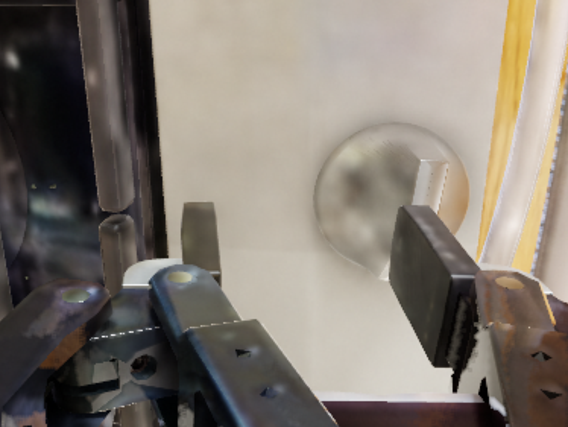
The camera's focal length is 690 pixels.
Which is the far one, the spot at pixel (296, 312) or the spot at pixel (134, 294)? the spot at pixel (296, 312)
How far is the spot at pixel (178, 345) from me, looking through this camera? around 104 mm
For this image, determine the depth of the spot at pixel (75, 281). around 118 mm
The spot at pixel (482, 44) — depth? around 207 mm
